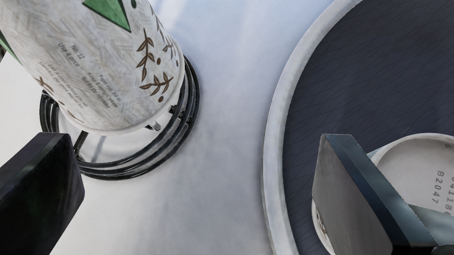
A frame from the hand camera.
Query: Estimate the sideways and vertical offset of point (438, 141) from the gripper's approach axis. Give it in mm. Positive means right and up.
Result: (110, -28)
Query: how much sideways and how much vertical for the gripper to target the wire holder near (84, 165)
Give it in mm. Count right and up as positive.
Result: (-123, -114)
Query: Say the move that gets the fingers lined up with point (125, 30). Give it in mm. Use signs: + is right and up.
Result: (-40, 21)
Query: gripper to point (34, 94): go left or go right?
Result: left
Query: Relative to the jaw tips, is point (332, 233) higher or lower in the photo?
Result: lower
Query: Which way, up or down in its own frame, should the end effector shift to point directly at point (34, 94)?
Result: down
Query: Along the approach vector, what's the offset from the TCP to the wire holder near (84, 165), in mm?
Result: 156
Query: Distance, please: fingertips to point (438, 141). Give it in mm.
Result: 125
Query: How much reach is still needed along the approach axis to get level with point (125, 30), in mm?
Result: 72
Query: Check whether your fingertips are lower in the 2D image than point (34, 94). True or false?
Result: true
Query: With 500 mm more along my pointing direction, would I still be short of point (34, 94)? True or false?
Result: false
